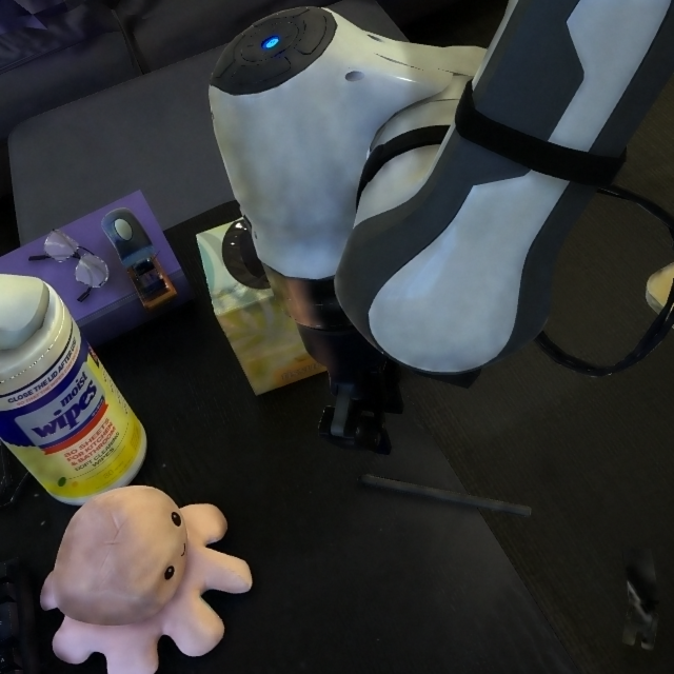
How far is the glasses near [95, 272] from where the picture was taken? 96.0 cm
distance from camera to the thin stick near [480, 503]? 77.0 cm
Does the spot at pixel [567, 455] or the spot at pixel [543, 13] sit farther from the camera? The spot at pixel [567, 455]
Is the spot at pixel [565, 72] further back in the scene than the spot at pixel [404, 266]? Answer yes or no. No
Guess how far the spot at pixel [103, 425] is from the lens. 80.4 cm
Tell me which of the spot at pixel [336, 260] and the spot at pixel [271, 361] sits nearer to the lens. The spot at pixel [336, 260]
